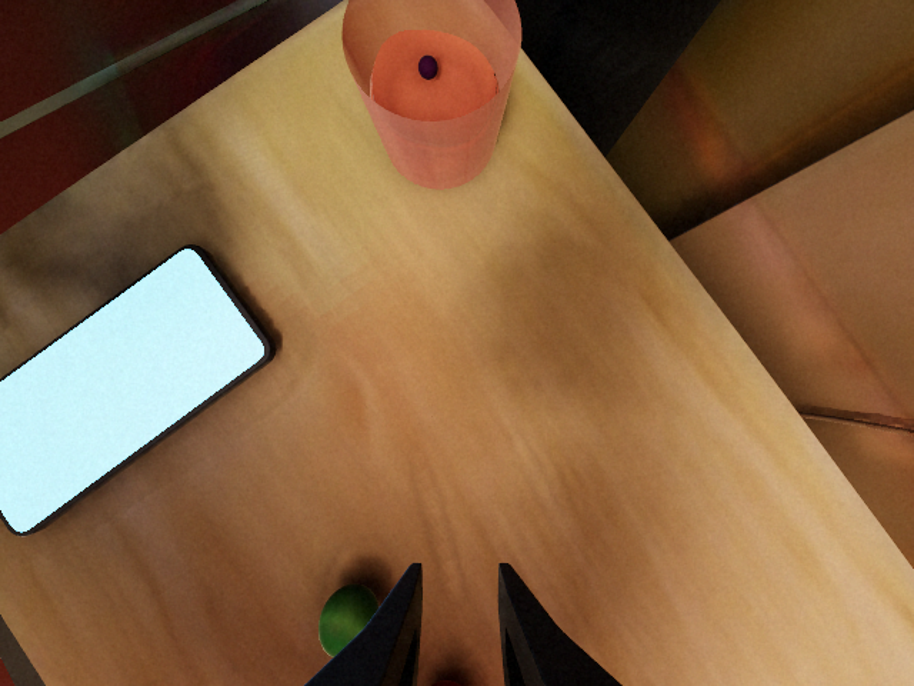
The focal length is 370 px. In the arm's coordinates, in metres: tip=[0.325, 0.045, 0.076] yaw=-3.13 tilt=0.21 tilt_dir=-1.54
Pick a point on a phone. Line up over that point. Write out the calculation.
Phone: pixel (44, 458)
Where the gripper would land: (459, 480)
Error right in the image ≈ -0.208 m
Error up in the image ≈ 0.013 m
Image right, in the arm's axes = (cos(yaw), sin(yaw)) = (cos(-3.13), sin(-3.13)) = (-1.000, -0.012)
Image up, in the arm's axes = (-sin(yaw), cos(yaw)) = (0.012, -1.000)
Move = error right × image right + error up × image up = -0.208 × (-1.000, -0.012) + 0.013 × (0.012, -1.000) = (0.208, -0.011) m
Goal = tip + move = (0.325, 0.045) + (0.208, -0.011) = (0.533, 0.034) m
Distance to move = √(0.208² + (-0.011)²) = 0.208 m
Lined up already (within 0.02 m)? 0.208 ≥ 0.02, so no
